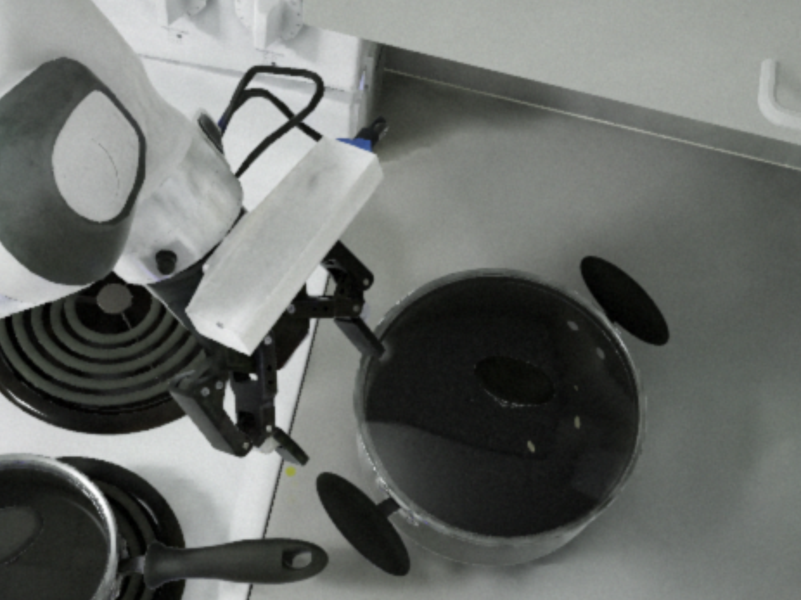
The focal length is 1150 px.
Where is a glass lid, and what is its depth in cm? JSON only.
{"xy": [445, 419], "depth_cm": 87.0}
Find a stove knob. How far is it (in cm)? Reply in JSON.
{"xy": [284, 11], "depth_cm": 86.3}
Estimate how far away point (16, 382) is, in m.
0.951
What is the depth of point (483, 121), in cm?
111.8
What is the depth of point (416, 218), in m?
1.069
